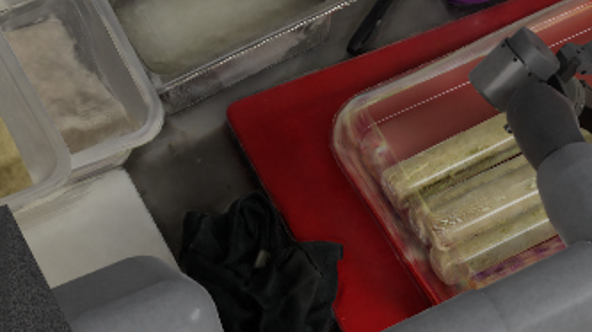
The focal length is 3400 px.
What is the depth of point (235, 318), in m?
3.624
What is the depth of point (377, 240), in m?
3.684
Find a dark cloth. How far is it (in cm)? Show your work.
Pixel: (272, 279)
Endpoints: (183, 226), (333, 321)
Span in the image = √((333 − 183)² + (321 − 226)²) = 178 px
Real span ≈ 19.5 cm
Depth = focal length × real span ÷ span in the image = 3400 × 19.5 ÷ 178 = 372.5 cm
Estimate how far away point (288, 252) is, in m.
3.651
